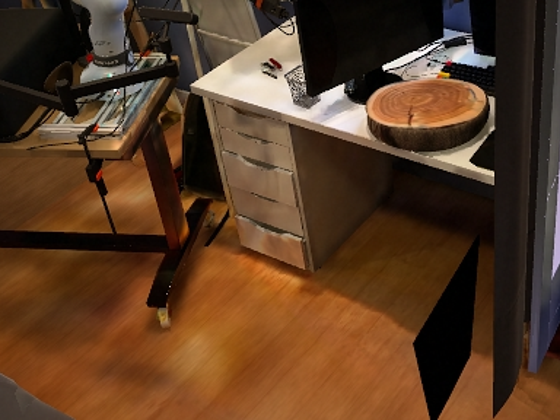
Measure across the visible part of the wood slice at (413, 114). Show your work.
True size ≈ 37.2 cm
Opposite edges: (367, 114), (489, 114)
Size in pixels = 489 - 367 = 122 px
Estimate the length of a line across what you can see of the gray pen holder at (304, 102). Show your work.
True size ≈ 13.5 cm
Opposite edges: (290, 71), (310, 106)
Size in pixels = sqrt((310 - 290)^2 + (106 - 71)^2) = 40 px
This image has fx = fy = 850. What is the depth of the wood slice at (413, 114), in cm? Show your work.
Distance from the camera = focal length * true size / size in pixels = 850 * 37.2 / 122 = 259.2 cm
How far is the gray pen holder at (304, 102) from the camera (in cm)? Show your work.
Distance from the camera = focal length * true size / size in pixels = 850 * 13.5 / 40 = 286.9 cm
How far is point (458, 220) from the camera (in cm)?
341.7
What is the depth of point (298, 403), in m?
2.751
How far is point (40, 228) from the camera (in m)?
3.619
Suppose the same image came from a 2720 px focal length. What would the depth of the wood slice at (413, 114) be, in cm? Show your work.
Distance from the camera = focal length * true size / size in pixels = 2720 * 37.2 / 122 = 829.4 cm
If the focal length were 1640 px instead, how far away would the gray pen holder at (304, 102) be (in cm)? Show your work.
Distance from the camera = focal length * true size / size in pixels = 1640 * 13.5 / 40 = 553.5 cm
